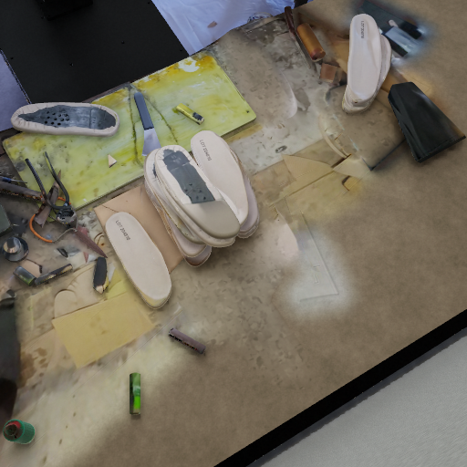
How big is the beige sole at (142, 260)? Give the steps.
Physical size ≈ 25.3 cm
Edge pixels: (117, 212), (164, 303)
Size in pixels = √((164 - 117)² + (303 - 212)²) = 102 px
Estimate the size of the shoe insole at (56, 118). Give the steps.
Physical size ≈ 27.0 cm
Edge pixels: (11, 116), (120, 121)
Size in pixels = √((120 - 11)² + (121 - 116)²) = 109 px
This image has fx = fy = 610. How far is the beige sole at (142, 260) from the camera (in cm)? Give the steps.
Distance = focal length · physical size / size in pixels = 610 · 25.3 / 102 = 151.3 cm
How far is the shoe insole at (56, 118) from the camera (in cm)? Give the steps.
Distance = focal length · physical size / size in pixels = 610 · 27.0 / 109 = 151.1 cm
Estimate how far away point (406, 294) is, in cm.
146.4
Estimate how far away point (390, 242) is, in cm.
151.3
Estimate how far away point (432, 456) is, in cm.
28.3
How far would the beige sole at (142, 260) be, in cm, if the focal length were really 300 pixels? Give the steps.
Distance = focal length · physical size / size in pixels = 300 · 25.3 / 102 = 74.4 cm
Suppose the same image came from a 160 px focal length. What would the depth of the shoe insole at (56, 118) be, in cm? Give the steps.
Distance = focal length · physical size / size in pixels = 160 · 27.0 / 109 = 39.6 cm
